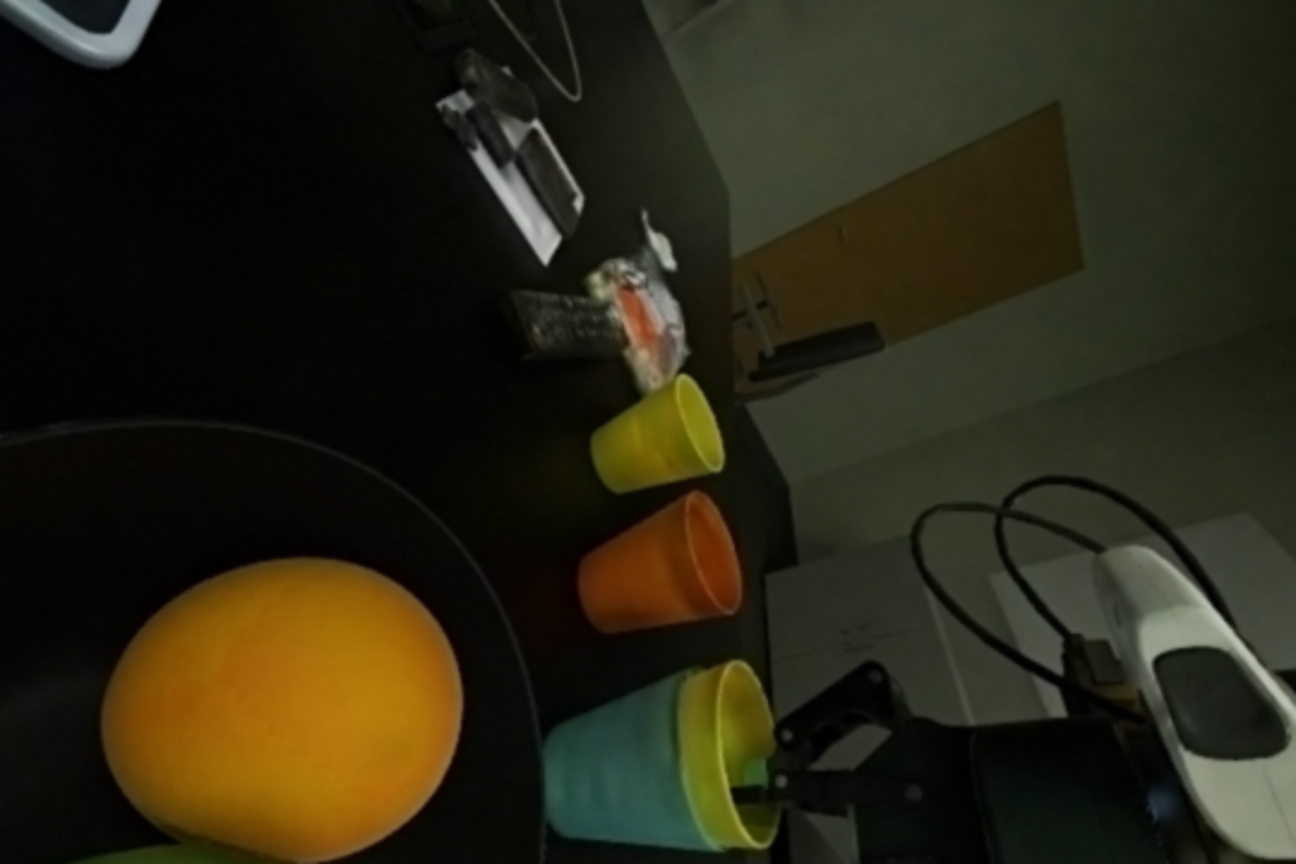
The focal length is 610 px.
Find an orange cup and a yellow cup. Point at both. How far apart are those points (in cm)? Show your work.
Orange cup: pixel (654, 553), depth: about 36.1 cm
Yellow cup: pixel (642, 454), depth: about 44.6 cm
Gap in the image plane: about 5.8 cm
Depth gap = 44.6 - 36.1 = 8.5 cm
Total distance = sqrt(gap in the image plane^2 + depth gap^2) = sqrt(5.8^2 + 8.5^2) = 10.3 cm
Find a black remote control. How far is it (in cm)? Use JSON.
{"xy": [531, 313], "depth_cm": 42.6}
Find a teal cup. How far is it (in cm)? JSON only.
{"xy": [613, 774], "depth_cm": 27.5}
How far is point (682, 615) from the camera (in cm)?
36.6
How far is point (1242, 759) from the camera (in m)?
0.165
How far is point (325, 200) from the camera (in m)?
0.308
